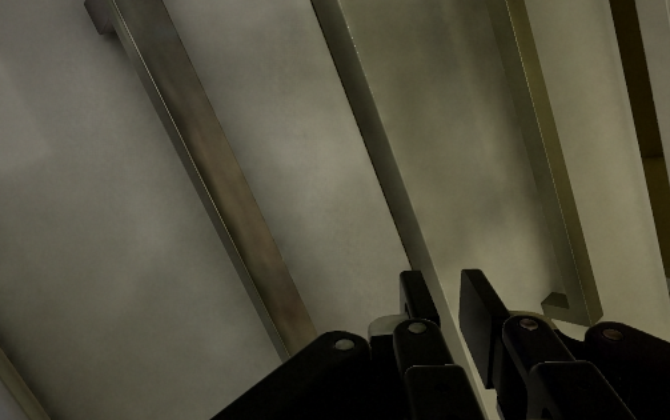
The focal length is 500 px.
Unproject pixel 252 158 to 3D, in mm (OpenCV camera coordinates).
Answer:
(-32, -20, 201)

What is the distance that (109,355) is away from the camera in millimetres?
176

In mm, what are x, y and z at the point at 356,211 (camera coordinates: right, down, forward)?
(10, 1, 228)

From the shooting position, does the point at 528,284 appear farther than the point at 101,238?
Yes

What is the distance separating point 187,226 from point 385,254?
0.09 m

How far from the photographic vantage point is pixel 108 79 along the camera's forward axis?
17.4 cm

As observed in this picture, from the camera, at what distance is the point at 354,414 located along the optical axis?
4.49 inches

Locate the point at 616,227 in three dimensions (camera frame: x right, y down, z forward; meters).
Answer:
(0.198, 0.012, 0.340)

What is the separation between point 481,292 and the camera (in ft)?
0.47

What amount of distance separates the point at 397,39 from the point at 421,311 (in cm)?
14.5

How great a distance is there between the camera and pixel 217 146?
6.34 inches

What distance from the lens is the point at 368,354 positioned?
4.50 inches

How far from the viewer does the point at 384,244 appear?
23.7 cm

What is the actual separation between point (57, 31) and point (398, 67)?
0.445ft

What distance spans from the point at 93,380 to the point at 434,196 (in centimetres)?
16.3

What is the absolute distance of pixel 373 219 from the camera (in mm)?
233

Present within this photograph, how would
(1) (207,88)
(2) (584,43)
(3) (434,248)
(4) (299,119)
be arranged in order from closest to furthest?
(1) (207,88)
(4) (299,119)
(3) (434,248)
(2) (584,43)

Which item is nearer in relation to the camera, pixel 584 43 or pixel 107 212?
pixel 107 212

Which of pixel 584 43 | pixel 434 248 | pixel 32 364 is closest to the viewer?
pixel 32 364

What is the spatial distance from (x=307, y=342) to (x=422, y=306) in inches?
2.32

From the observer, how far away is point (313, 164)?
21.5cm

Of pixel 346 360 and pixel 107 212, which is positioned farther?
pixel 107 212

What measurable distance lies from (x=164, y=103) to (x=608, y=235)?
1.001 feet
